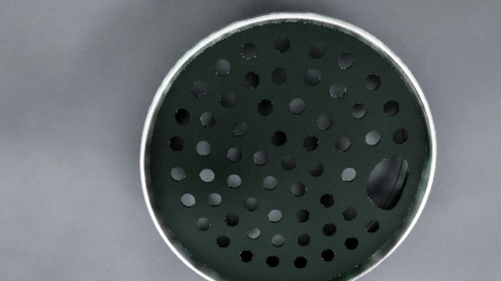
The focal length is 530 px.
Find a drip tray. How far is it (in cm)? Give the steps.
Pixel: (420, 201)
Edge pixels: (181, 260), (391, 50)
Size in pixels = sqrt((391 - 181)**2 + (260 - 50)**2) = 297 px
Physical size ~ 9.1 cm
Depth = focal length * physical size / size in pixels = 530 * 9.1 / 297 = 16.2 cm
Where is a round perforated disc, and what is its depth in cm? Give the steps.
Pixel: (326, 156)
Edge pixels: (150, 155), (424, 155)
Size in pixels = 424 - 150 = 274 px
Physical size ~ 8.3 cm
Depth = focal length * physical size / size in pixels = 530 * 8.3 / 274 = 16.1 cm
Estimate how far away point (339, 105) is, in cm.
15.3
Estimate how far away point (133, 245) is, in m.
0.208
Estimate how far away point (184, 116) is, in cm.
16.7
